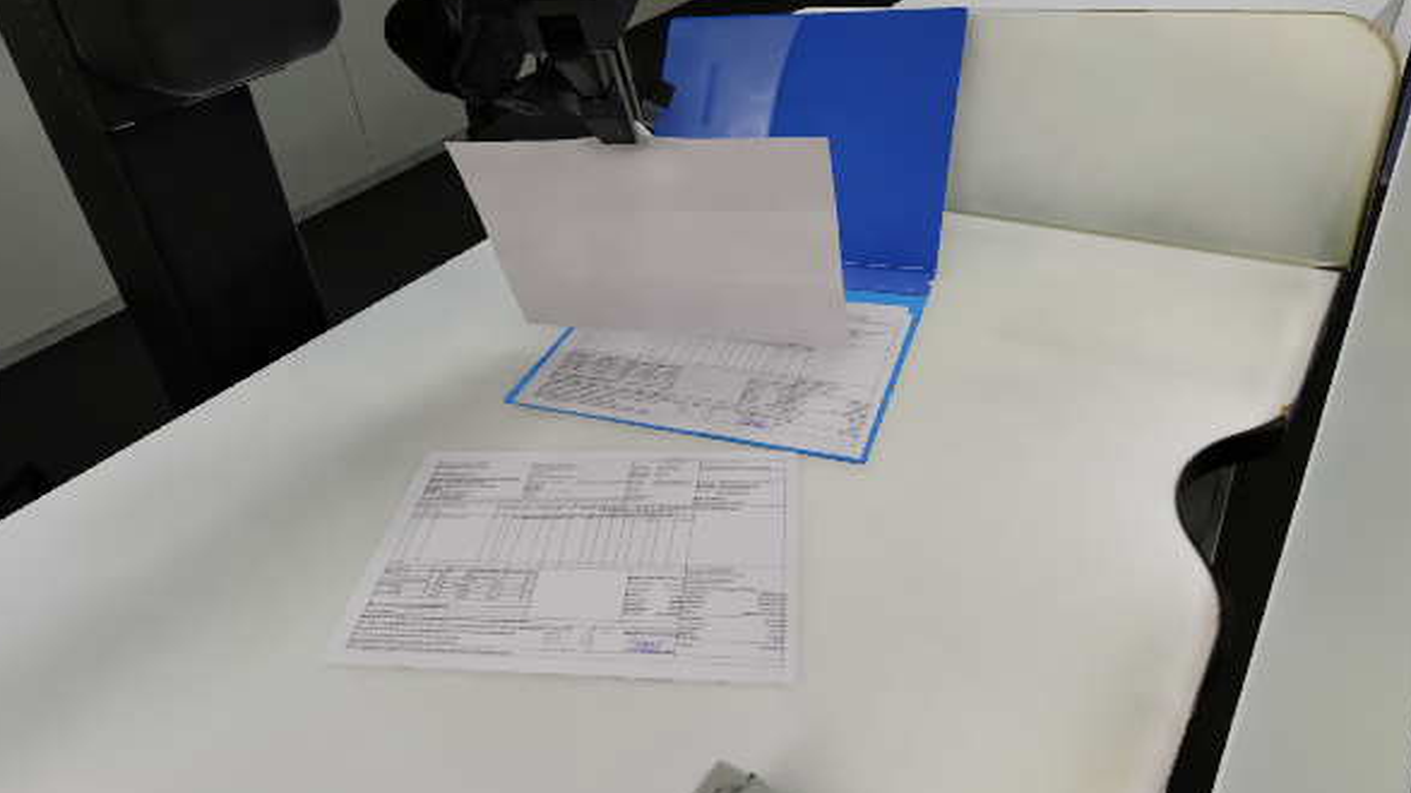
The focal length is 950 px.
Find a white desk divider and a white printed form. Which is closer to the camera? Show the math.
White desk divider: pixel (1258, 104), depth ≈ 80.9 cm
White printed form: pixel (700, 205), depth ≈ 70.9 cm
Comparison: 70.9 < 80.9
Closer: white printed form
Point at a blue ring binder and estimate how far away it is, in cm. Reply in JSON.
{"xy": [796, 68], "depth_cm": 98.5}
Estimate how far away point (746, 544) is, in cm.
63.2
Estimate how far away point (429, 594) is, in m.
0.633
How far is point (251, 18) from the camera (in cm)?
74.0
